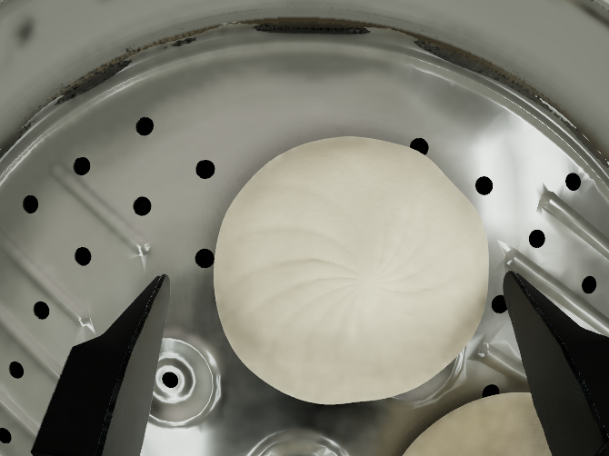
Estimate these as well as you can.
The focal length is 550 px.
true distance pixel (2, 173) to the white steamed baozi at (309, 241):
10.8 cm.
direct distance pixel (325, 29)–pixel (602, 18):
8.2 cm.
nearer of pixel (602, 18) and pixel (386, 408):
Pixel (602, 18).
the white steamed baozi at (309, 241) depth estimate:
11.3 cm.
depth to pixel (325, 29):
15.8 cm.
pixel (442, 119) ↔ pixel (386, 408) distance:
8.8 cm.
